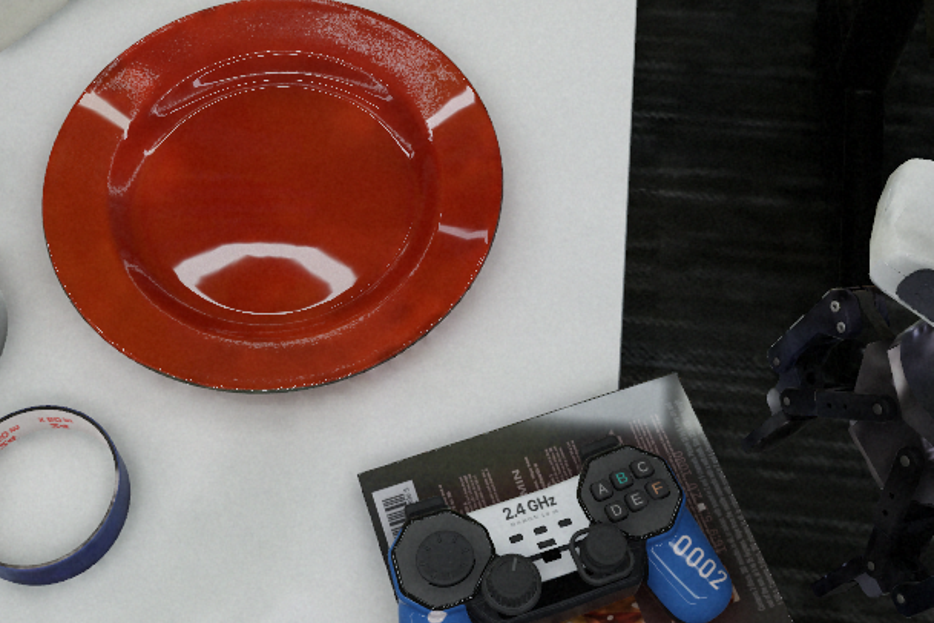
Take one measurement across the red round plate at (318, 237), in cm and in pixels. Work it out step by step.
Real span: about 25.8 cm
Edge pixels: (41, 195), (503, 195)
Apparent span = 503 - 41 = 462 px
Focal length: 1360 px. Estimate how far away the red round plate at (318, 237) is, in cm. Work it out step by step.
Distance from the camera = focal length * real span / apparent span = 1360 * 25.8 / 462 = 75.9 cm
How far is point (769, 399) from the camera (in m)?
0.667
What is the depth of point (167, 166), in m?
0.795
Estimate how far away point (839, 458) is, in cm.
143.9
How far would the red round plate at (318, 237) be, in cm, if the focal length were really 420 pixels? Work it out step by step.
Distance from the camera = focal length * real span / apparent span = 420 * 25.8 / 462 = 23.5 cm
